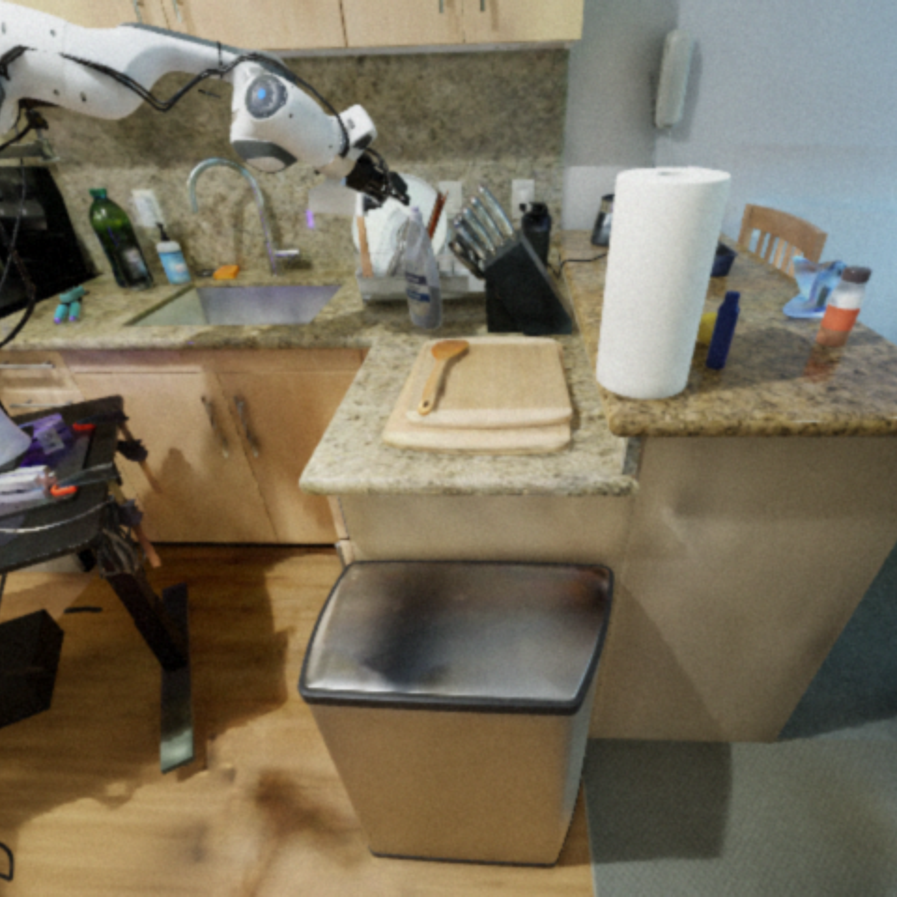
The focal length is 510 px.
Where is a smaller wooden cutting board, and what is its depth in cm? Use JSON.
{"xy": [499, 378], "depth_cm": 97.2}
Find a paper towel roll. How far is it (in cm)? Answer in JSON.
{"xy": [654, 286], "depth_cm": 63.7}
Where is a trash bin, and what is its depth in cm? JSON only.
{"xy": [486, 767], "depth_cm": 81.2}
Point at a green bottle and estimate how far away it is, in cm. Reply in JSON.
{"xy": [99, 221], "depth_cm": 151.0}
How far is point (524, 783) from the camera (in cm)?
84.0
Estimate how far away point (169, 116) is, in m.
1.52
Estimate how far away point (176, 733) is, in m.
1.23
